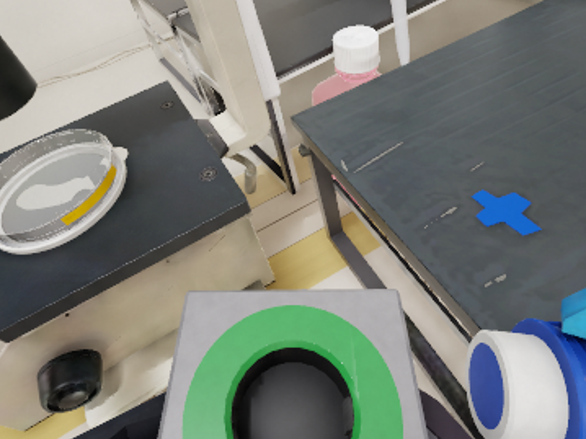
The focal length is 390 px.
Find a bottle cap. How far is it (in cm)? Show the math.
Pixel: (363, 56)
Edge pixels: (356, 26), (356, 73)
Apparent size = 73 - 26 = 47 px
Physical size ≈ 4.4 cm
Depth = focal length * physical size / apparent size = 390 * 4.4 / 47 = 36.5 cm
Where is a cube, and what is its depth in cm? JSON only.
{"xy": [335, 381], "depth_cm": 12.1}
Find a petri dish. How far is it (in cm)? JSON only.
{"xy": [12, 209], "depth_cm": 24.7}
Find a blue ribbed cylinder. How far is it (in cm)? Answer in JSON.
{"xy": [568, 430], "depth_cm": 10.4}
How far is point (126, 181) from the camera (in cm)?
27.5
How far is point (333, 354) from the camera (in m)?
0.114
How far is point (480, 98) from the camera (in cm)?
30.1
